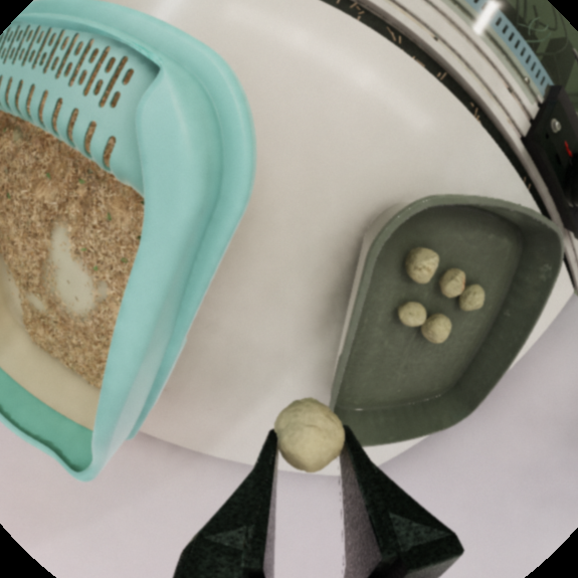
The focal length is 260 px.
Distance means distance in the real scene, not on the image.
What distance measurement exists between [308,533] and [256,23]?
0.842m

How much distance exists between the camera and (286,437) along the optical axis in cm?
9.5

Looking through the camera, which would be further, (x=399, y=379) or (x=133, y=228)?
(x=399, y=379)

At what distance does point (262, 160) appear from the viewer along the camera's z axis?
0.628 ft

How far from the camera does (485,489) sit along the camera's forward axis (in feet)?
1.021

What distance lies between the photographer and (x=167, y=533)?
0.987ft

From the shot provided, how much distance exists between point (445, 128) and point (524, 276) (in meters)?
0.208

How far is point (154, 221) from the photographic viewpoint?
3.85 inches

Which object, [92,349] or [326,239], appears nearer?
[326,239]

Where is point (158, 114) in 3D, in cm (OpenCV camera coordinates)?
(-5.0, -6.6, 7.5)

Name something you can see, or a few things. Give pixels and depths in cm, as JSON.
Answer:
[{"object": "turquoise litter box", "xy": [183, 137], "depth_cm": 8.2}]

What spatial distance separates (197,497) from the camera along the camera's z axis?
39.8 cm

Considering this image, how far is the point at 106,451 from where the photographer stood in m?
0.154

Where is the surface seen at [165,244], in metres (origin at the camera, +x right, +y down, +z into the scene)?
(-0.053, -0.019, 0.102)

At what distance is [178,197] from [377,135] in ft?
0.561

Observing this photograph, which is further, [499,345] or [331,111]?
[499,345]

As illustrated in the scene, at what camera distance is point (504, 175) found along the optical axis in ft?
0.626

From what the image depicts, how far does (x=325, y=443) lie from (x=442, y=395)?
1.280ft
